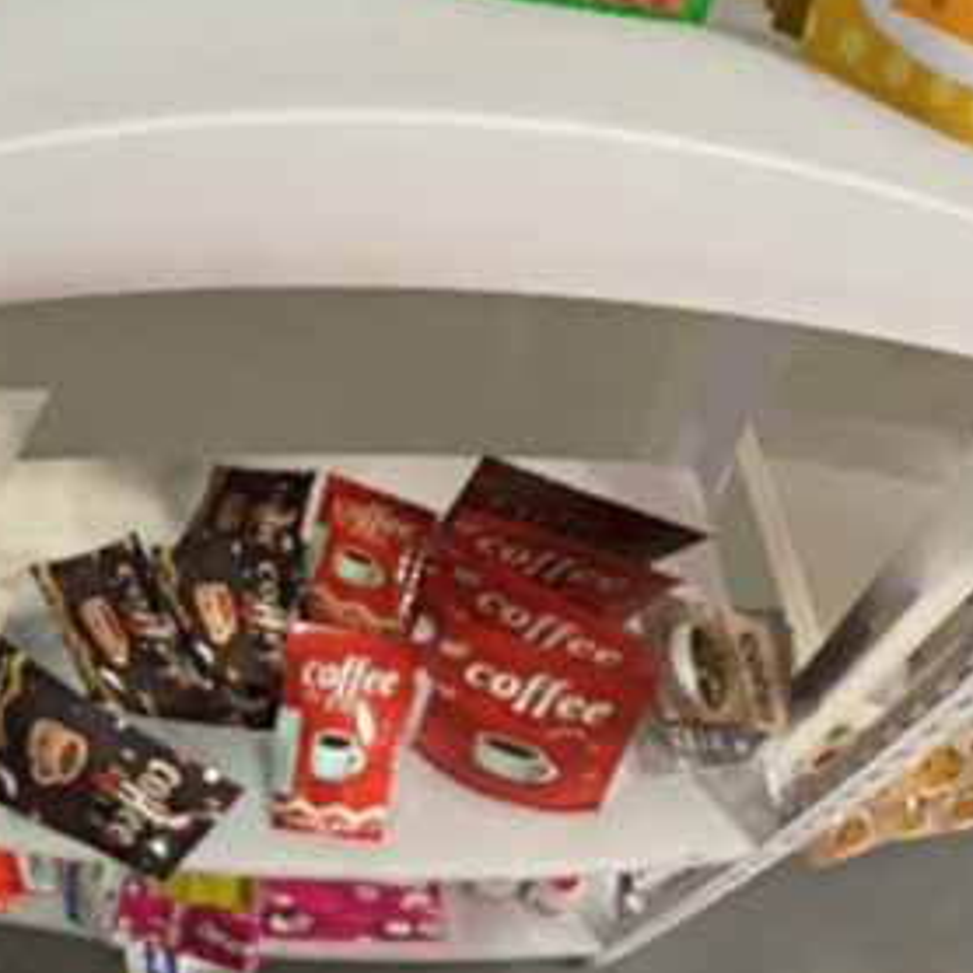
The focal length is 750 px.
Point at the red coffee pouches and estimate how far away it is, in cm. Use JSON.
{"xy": [544, 544], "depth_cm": 42.3}
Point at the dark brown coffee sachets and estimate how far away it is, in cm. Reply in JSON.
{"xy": [127, 642], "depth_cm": 42.4}
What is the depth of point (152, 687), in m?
0.429
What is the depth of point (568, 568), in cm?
43.0
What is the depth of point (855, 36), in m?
0.149
